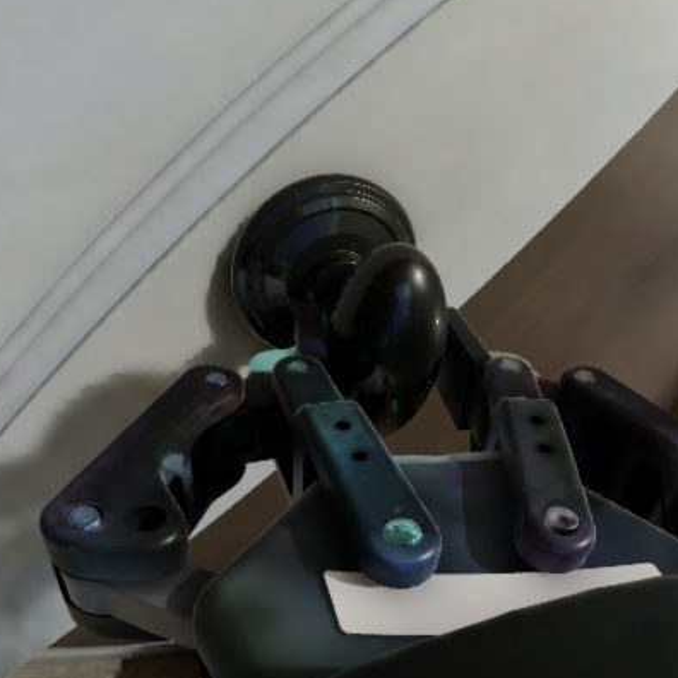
Measured from the camera, the point at <26, 416> is eighteen centimetres away.
The z-distance from the camera to the point at <163, 317> is eighteen centimetres.
Depth comparison of the point at <38, 622> and the point at <351, 636>: the farther is the point at <38, 622>.
In the comparison between the point at <654, 293> and the point at <206, 637>, the closer to the camera is the point at <206, 637>.
